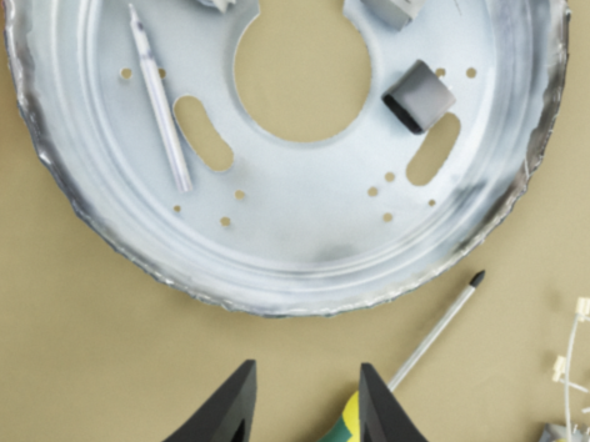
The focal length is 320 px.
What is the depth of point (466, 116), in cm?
17.8
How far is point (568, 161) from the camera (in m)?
0.19
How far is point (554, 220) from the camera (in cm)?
19.0
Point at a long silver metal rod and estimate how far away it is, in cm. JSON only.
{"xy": [159, 98], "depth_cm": 16.1}
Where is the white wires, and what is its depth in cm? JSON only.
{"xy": [581, 306], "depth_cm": 18.2}
